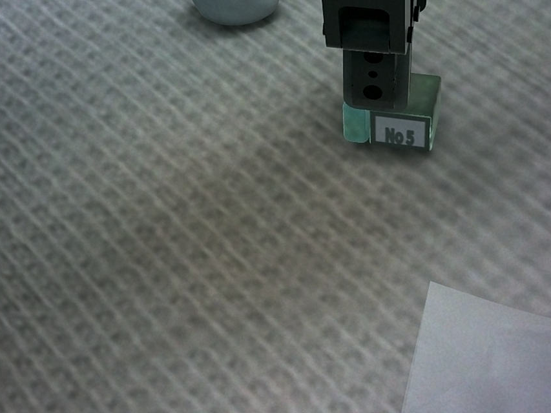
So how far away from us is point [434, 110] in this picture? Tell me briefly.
That's 46.6 cm.
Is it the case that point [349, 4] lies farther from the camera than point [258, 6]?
No.
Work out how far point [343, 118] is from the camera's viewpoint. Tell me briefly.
About 47.4 cm.
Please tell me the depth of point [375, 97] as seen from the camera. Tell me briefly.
I'd estimate 41.8 cm.
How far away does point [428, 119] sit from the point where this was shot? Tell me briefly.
Depth: 46.3 cm.
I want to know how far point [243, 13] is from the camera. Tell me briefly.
Roughly 52.6 cm from the viewpoint.
